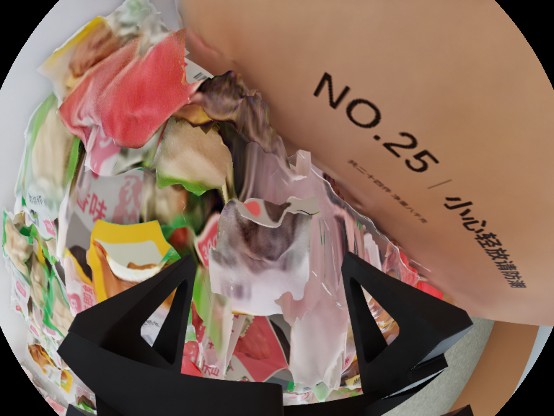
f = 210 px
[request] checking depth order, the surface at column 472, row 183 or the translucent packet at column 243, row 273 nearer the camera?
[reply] The surface at column 472, row 183.
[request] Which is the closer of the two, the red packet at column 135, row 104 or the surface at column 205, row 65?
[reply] The red packet at column 135, row 104.
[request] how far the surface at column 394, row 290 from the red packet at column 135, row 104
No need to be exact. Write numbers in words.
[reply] Eighteen centimetres.
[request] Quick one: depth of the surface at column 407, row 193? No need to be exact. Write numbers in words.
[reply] Fourteen centimetres.
